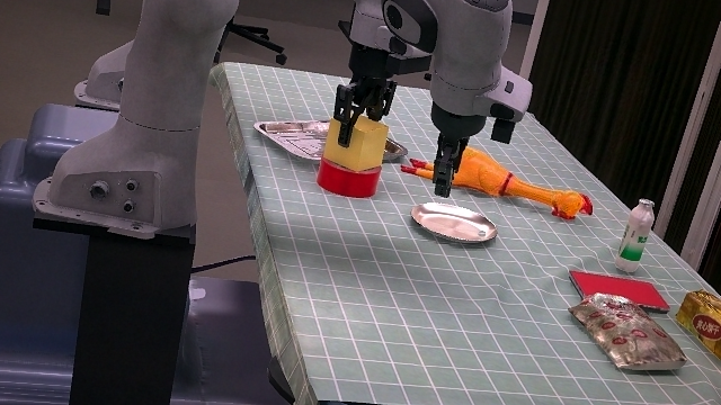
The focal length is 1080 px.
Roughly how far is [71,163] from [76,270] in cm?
30.6

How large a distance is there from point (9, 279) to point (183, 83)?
1.640 ft

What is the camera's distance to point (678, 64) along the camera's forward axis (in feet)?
8.192

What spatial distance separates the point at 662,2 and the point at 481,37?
4.450 ft

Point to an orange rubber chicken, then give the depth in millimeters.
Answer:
(567, 206), 1844 millimeters

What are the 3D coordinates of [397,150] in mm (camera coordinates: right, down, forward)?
(68, -97, 2003)

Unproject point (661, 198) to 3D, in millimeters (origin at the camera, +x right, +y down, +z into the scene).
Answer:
(713, -9, 2567)

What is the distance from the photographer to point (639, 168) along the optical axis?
260.7cm

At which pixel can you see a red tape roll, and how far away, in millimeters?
[356, 187], 1747 millimeters

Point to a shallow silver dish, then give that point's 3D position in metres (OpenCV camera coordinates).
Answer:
[451, 218], at (0.146, 0.026, 1.751)

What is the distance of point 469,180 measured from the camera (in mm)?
1880

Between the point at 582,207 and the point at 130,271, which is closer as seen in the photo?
the point at 130,271

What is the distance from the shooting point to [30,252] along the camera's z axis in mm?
1668

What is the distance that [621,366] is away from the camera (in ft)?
4.489

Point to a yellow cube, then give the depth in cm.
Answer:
(362, 141), 172.2 cm

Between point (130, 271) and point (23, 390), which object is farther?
point (23, 390)

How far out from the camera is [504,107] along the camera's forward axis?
1385 mm

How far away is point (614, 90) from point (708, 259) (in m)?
0.711

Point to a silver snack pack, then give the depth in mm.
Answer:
(640, 335), 1400 mm

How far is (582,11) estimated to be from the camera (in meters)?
2.701

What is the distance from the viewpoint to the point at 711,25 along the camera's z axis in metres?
2.424
